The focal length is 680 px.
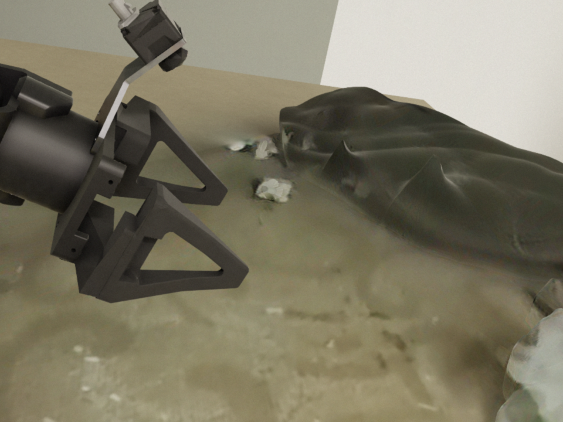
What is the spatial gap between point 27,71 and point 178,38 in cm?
10.0

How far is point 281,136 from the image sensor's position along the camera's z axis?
44.69 inches

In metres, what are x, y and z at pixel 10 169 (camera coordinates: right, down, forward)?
(-0.142, -0.022, 0.359)

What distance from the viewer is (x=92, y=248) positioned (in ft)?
1.204

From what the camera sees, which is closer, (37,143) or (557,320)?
(37,143)

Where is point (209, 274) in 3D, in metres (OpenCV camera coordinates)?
(-0.040, 0.036, 0.382)

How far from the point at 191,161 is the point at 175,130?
0.076 feet

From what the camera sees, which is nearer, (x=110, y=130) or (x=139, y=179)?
(x=110, y=130)

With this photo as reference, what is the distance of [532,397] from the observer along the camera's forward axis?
583 mm

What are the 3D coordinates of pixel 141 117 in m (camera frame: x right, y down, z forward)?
(-0.088, -0.058, 0.424)

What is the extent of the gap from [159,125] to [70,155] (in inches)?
3.61

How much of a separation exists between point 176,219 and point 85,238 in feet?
0.177

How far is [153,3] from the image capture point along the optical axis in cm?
36.0

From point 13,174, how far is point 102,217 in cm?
5.4

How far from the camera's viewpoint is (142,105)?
44.3cm

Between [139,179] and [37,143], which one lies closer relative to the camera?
[37,143]

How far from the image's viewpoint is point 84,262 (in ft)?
1.179

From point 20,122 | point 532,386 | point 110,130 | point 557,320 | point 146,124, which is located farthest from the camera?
point 557,320

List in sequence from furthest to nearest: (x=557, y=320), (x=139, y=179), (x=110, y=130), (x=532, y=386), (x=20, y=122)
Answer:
(x=557, y=320)
(x=532, y=386)
(x=139, y=179)
(x=110, y=130)
(x=20, y=122)

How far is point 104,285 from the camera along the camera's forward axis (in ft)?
1.151

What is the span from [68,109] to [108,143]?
33mm

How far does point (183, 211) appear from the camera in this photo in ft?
1.154

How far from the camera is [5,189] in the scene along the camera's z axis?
1.217ft
